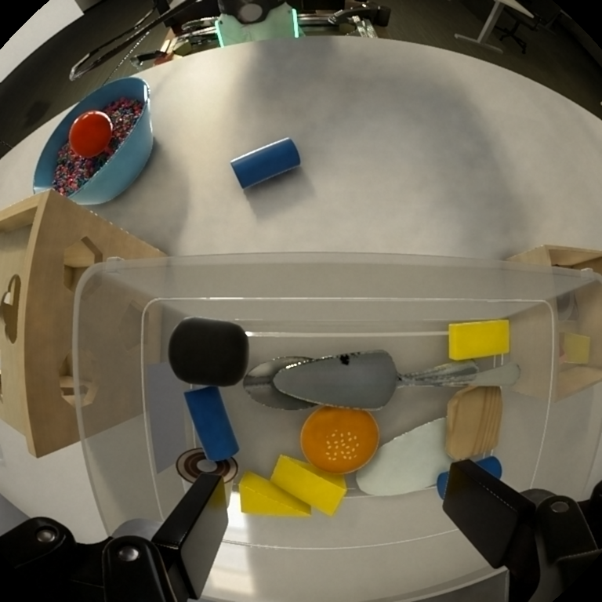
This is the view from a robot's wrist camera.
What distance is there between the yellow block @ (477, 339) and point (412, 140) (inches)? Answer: 8.2 inches.
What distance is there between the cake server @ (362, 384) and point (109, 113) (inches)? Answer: 15.8 inches.
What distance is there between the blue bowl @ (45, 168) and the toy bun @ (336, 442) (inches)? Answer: 17.0 inches.
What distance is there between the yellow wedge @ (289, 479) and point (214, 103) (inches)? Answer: 15.7 inches.
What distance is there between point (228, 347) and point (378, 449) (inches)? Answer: 5.8 inches.
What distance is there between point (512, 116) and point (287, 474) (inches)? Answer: 20.4 inches.
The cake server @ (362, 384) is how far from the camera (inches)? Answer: 7.4 inches.
